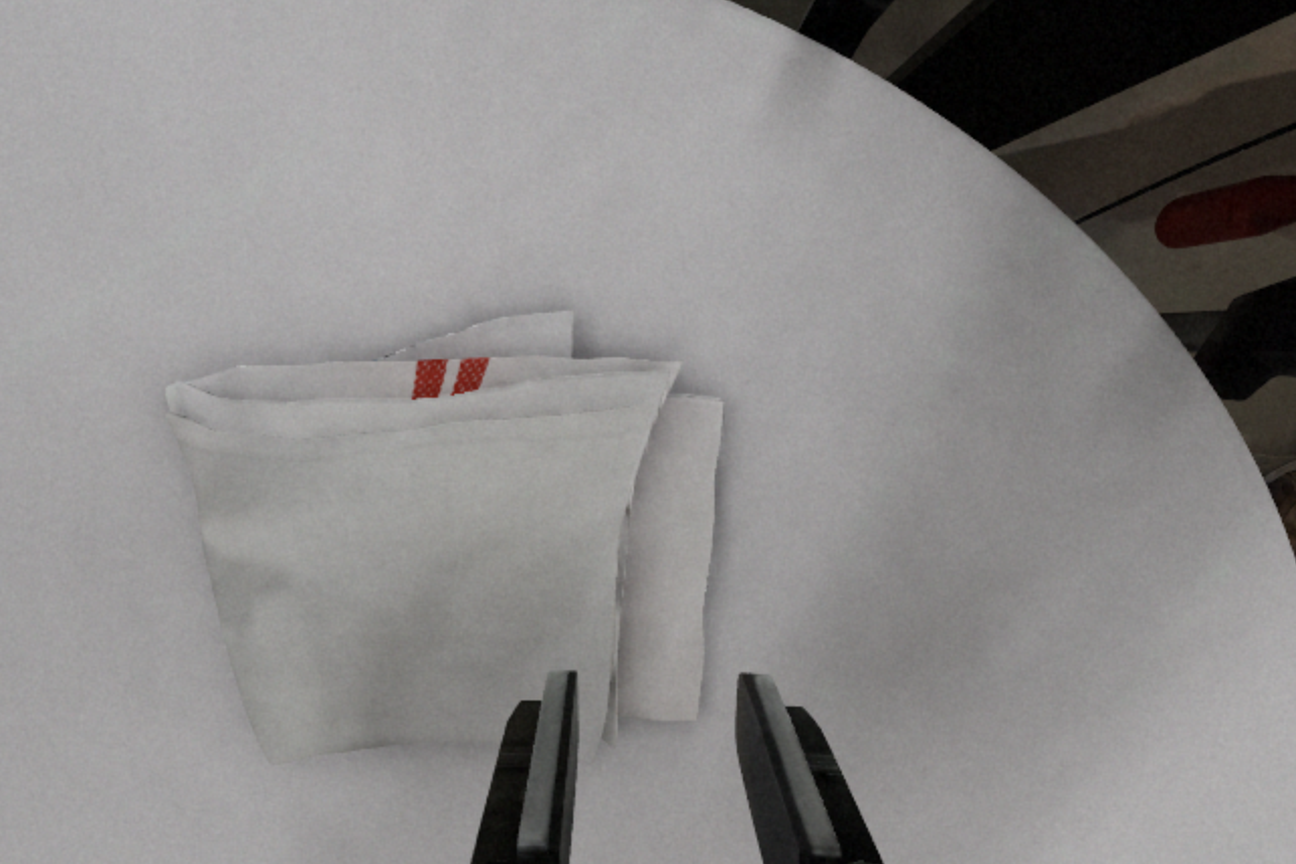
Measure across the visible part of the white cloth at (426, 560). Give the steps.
Real size ≈ 14.6 cm
Opposite edges: (205, 560), (625, 560)
Size in the image = 625 - 205 = 420 px
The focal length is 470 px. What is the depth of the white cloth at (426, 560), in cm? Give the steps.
Distance = focal length · real size / size in the image = 470 · 14.6 / 420 = 16.3 cm
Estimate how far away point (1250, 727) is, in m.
0.20
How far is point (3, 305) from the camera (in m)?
0.16
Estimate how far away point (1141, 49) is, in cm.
21.0
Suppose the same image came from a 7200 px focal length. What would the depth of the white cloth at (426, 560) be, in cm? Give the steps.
Distance = focal length · real size / size in the image = 7200 · 14.6 / 420 = 250.3 cm
